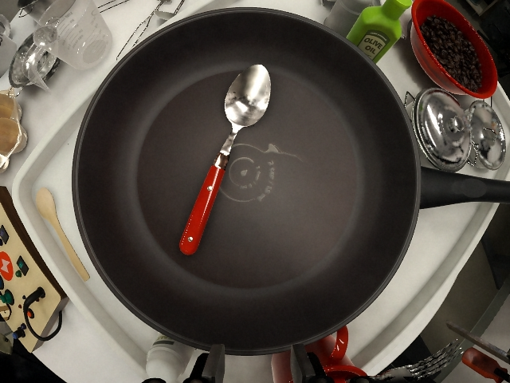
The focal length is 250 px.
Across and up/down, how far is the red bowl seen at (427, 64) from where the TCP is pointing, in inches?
Right: 8.3 inches and up: 10.4 inches.
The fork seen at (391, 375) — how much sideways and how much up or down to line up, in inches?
Right: 4.2 inches and down: 1.7 inches.
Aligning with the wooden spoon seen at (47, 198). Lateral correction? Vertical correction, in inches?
Left: 10.0 inches and up: 4.0 inches.
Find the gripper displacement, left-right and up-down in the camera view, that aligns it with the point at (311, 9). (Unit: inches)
Right: 2.8 inches and up: 13.6 inches.
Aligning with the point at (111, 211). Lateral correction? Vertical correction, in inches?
Left: 5.5 inches and up: 3.5 inches.
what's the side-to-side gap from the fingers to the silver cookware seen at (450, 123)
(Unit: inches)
Right: 8.1 inches.
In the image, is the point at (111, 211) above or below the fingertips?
Above.
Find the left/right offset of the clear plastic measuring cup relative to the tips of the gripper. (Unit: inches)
Left: 7.6 inches.
